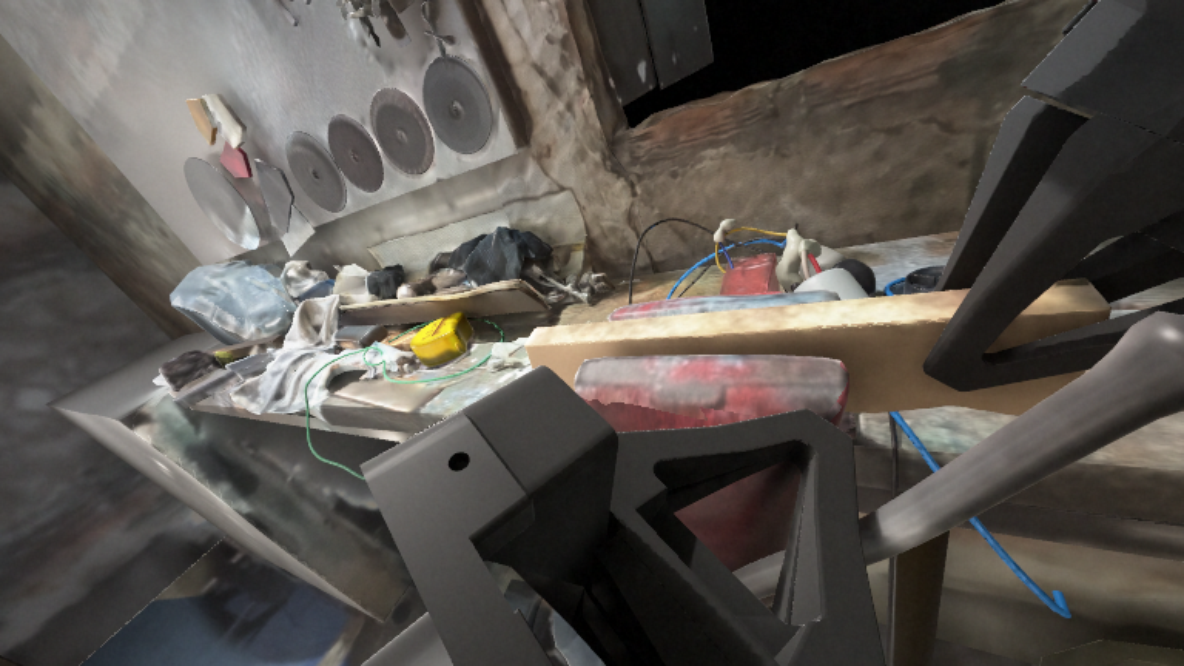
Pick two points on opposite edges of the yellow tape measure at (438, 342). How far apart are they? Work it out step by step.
Real size ≈ 8.0 cm
Opposite edges: (416, 354), (471, 326)
Size in the image = √((471 − 416)² + (354 − 326)²) = 62 px
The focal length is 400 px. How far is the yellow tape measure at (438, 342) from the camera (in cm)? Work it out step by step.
Depth = focal length × real size ÷ size in the image = 400 × 8.0 ÷ 62 = 51.6 cm
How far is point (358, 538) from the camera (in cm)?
123.4
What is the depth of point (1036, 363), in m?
0.116
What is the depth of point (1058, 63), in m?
0.110
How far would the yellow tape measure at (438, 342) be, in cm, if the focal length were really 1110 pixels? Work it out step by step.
Depth = focal length × real size ÷ size in the image = 1110 × 8.0 ÷ 62 = 143.2 cm
